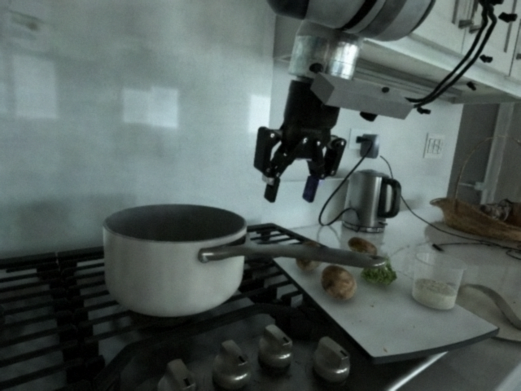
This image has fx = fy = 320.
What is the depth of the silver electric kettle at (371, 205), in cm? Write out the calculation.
Physical size ≈ 19.9 cm
Edges: (367, 232), (378, 171)
Size in the image = sqrt((378 - 367)^2 + (232 - 171)^2) = 62 px
Distance = focal length * physical size / size in the image = 320 * 19.9 / 62 = 102.7 cm
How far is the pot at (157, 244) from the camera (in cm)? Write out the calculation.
Physical size ≈ 31.5 cm
Edges: (104, 262), (367, 253)
Size in the image = sqrt((367 - 104)^2 + (262 - 253)^2) = 263 px
Distance = focal length * physical size / size in the image = 320 * 31.5 / 263 = 38.3 cm
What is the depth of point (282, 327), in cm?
46.3
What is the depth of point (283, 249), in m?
0.371
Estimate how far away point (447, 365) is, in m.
0.436
